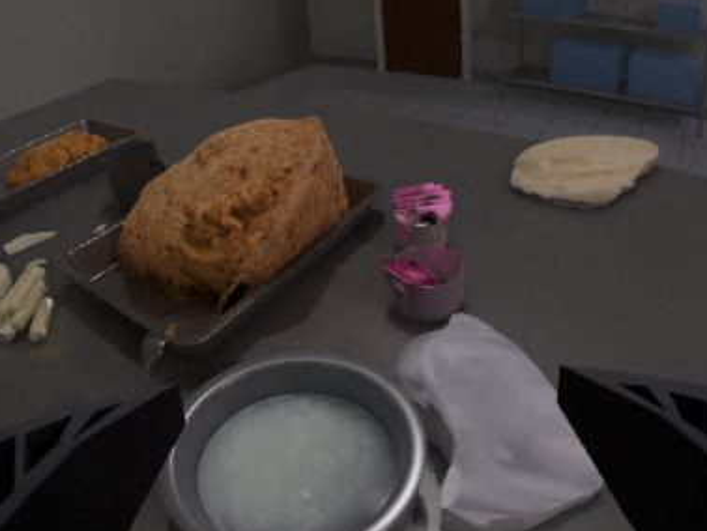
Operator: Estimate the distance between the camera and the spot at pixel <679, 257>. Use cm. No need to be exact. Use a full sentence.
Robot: The estimated depth of the spot at pixel <679, 257> from the camera is 57 cm.
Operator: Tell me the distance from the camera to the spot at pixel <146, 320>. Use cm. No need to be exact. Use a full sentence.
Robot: From the viewpoint of this photo, the spot at pixel <146, 320> is 50 cm away.
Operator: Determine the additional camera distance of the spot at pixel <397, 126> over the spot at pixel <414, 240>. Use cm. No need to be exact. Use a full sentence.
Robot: Relative to the spot at pixel <414, 240>, the spot at pixel <397, 126> is further back by 39 cm.
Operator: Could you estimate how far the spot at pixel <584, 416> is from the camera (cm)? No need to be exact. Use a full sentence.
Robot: The depth of the spot at pixel <584, 416> is 10 cm.
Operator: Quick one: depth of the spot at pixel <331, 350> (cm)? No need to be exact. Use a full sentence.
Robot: The estimated depth of the spot at pixel <331, 350> from the camera is 52 cm.
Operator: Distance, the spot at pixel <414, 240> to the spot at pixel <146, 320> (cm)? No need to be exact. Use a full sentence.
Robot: Measured in 3D, the distance from the spot at pixel <414, 240> to the spot at pixel <146, 320> is 32 cm.
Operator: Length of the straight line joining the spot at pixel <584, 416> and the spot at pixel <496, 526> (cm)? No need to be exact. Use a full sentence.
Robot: The Euclidean distance from the spot at pixel <584, 416> to the spot at pixel <496, 526> measures 27 cm.
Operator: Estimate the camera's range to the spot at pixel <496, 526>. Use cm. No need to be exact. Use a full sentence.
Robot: The estimated depth of the spot at pixel <496, 526> from the camera is 32 cm.
